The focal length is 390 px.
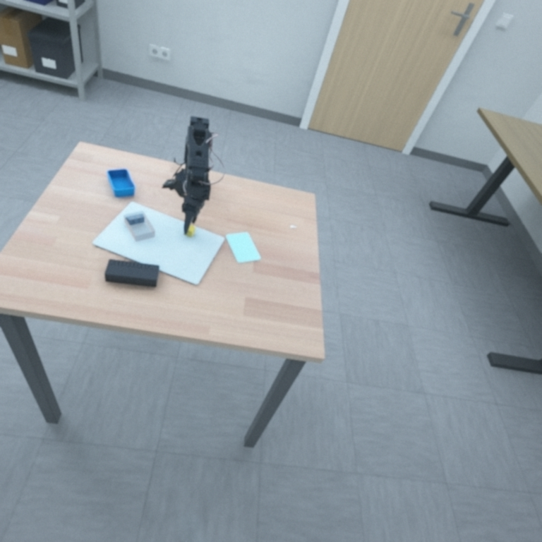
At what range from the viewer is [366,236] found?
2.542 metres

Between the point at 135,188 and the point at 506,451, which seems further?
the point at 506,451

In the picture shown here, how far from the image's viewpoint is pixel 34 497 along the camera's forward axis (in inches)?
49.19

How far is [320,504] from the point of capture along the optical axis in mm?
1433

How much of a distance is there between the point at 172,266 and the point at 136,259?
92 mm

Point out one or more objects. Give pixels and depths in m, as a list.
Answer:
- blue rectangular bin (121,180): 1.202 m
- pale blue-grey board (171,249): 1.061 m
- clear plastic container (147,234): 1.048 m
- light cyan rectangle (248,250): 1.133 m
- black box (144,277): 0.948 m

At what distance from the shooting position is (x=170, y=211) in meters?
1.167

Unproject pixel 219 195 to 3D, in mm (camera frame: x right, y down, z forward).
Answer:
(-168, -245, 1271)

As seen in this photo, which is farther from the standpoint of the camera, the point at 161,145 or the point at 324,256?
the point at 161,145

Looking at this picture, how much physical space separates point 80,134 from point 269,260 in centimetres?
205.7

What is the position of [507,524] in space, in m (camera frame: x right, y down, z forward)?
(0.929, 0.996, 1.543)

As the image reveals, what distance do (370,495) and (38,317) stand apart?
4.341ft

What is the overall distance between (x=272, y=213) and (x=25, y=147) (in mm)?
1884

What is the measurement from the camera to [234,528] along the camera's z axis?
1.321m

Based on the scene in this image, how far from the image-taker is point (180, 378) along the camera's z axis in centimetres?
162.1

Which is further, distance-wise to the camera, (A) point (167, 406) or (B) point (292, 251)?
(A) point (167, 406)

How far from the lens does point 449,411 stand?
1821mm

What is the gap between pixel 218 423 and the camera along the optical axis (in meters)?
1.537
